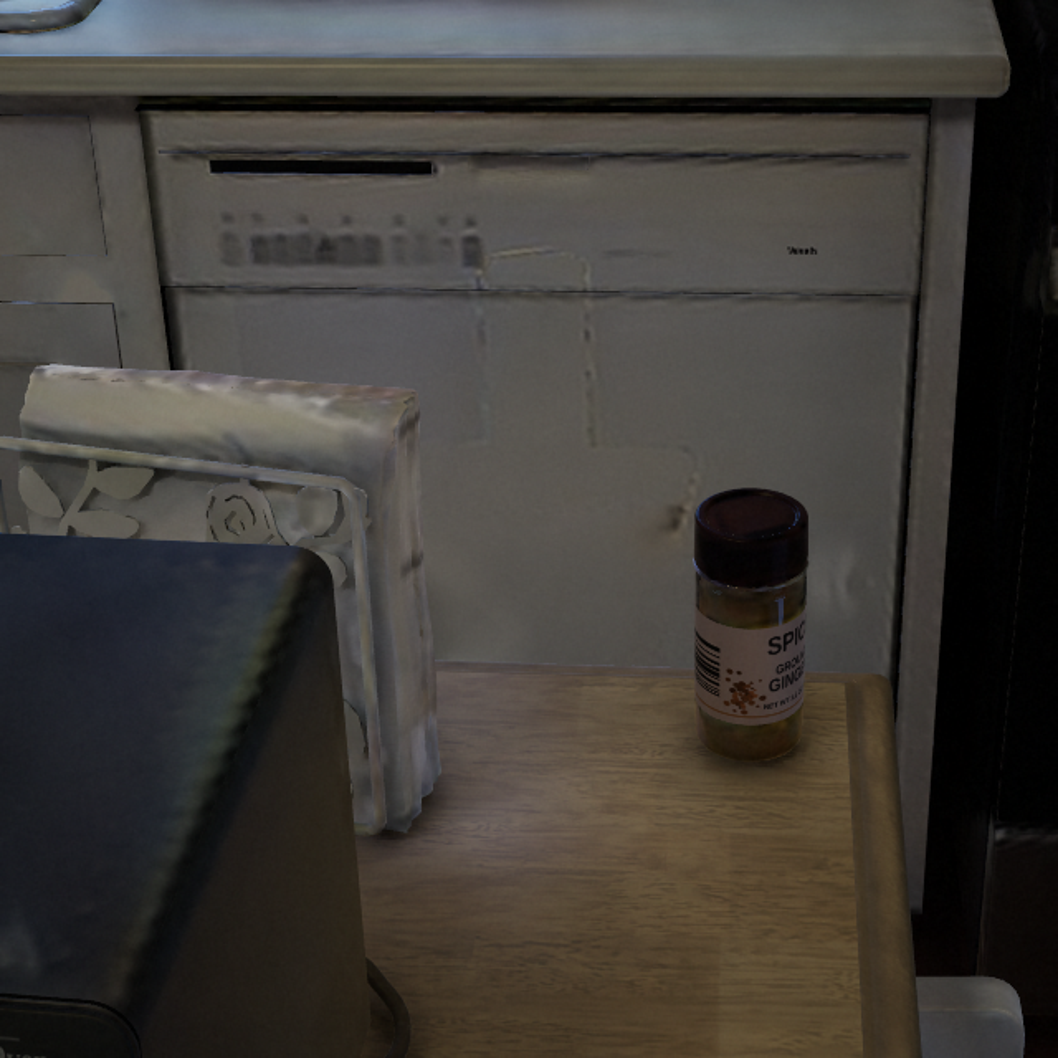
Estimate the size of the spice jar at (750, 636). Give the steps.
Physical span ~ 11.0 cm
Edges: (750, 488), (750, 762)
Span in the image = 762 - 488 = 274 px
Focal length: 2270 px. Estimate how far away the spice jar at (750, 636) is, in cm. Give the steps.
Distance from the camera = focal length * physical span / span in the image = 2270 * 11.0 / 274 = 91.1 cm
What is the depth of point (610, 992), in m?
0.797
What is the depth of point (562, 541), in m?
1.949
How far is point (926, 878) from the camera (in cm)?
228.9
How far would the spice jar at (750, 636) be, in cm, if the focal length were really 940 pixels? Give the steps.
Distance from the camera = focal length * physical span / span in the image = 940 * 11.0 / 274 = 37.7 cm
